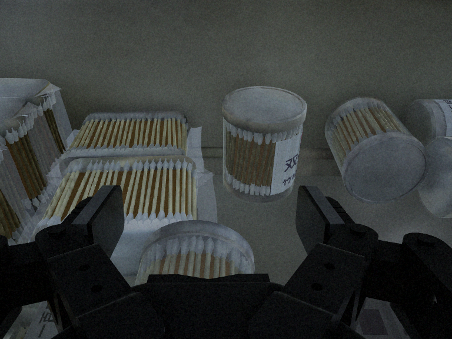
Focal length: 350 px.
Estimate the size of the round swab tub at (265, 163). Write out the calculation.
Actual size: about 8.9 cm
Edge pixels: (264, 86), (264, 204)
Size in pixels = 204 - 86 = 118 px
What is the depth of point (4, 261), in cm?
9.8
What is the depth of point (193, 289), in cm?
8.3
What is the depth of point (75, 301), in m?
0.07
